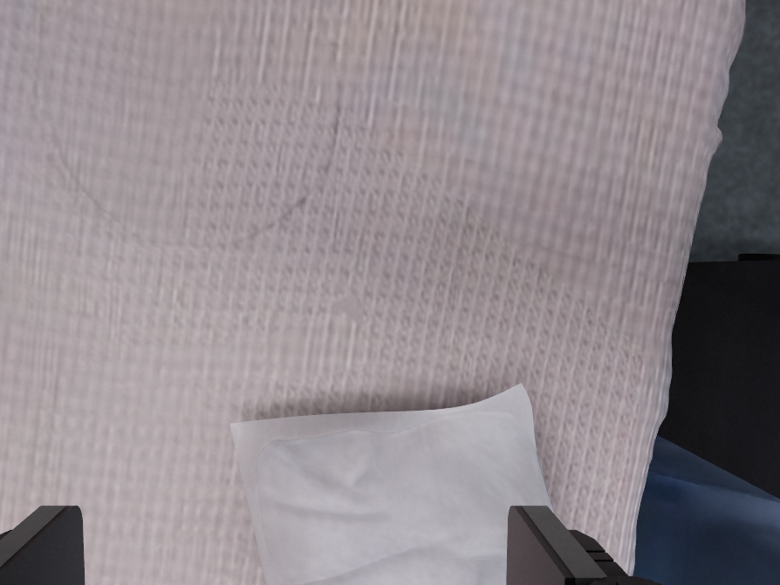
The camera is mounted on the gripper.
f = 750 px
| pixel 750,449 camera range | 0.475 m |
| fingertip plane to pixel 757,267 | 0.334 m |
| pixel 762,413 lateral side relative to the gripper | right |
| pixel 757,267 horizontal side vs hand | right |
| Gripper-view vertical move to pixel 757,267 | up |
| pixel 750,449 L/R of the jaws | right |
| axial distance tip to pixel 762,413 | 0.305 m |
